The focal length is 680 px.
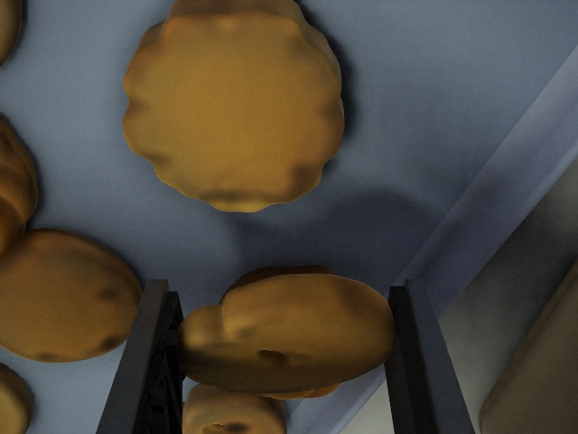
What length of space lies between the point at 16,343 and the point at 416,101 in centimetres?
11.9

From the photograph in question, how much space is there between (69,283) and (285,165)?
65 millimetres

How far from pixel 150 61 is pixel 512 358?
0.452ft

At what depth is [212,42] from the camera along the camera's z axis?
124 millimetres

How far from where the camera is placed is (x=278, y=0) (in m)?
0.129

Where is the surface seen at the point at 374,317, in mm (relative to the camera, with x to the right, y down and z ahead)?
(15, 18, 118)

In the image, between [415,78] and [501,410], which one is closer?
[415,78]

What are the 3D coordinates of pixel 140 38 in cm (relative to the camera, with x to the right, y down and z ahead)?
(-3.0, -3.6, 13.8)

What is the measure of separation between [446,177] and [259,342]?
0.065m

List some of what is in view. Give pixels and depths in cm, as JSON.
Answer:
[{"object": "scalloped round cookie", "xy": [275, 108], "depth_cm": 13.3}, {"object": "golden-brown round cookie", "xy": [302, 319], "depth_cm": 11.4}]

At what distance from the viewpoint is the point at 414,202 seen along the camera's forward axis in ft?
0.531

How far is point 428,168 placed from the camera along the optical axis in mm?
156

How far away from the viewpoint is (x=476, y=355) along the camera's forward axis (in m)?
0.201

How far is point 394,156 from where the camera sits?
155mm

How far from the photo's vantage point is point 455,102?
0.147 meters

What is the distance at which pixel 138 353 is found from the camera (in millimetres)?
116

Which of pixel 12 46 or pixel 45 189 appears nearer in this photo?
pixel 12 46

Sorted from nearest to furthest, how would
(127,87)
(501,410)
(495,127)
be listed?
1. (127,87)
2. (495,127)
3. (501,410)
